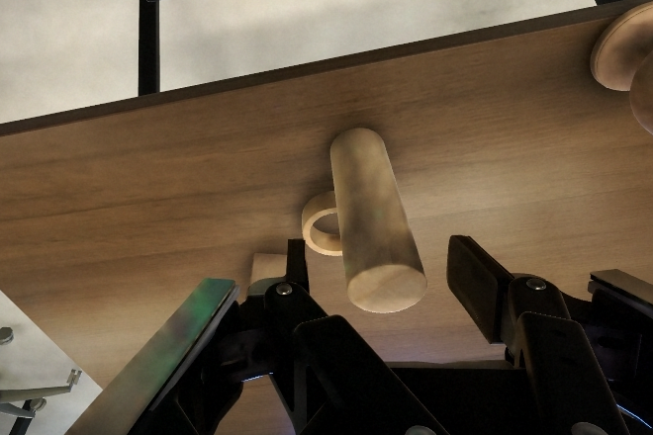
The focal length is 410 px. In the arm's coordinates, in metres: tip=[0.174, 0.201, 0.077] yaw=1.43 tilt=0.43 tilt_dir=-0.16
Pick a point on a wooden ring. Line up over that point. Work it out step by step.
Wooden ring: at (311, 233)
Spot straight below the gripper: (353, 149)
Error right in the image ≈ -0.023 m
Error up in the image ≈ -0.055 m
Image right, in the arm's axes = (cos(yaw), sin(yaw)) = (cos(1.43), sin(1.43)) = (0.140, 0.990)
Image up, in the arm's axes = (-sin(yaw), cos(yaw)) = (-0.990, 0.140)
Move = error right · image right + error up · image up = -0.023 · (0.140, 0.990) + (-0.055) · (-0.990, 0.140) = (0.051, -0.030) m
New position = tip + move = (0.174, 0.201) + (0.051, -0.030) = (0.225, 0.171) m
Distance to move = √(0.051² + (-0.030)²) = 0.059 m
Lined up before the move (within 0.02 m)? 0.059 ≥ 0.02, so no
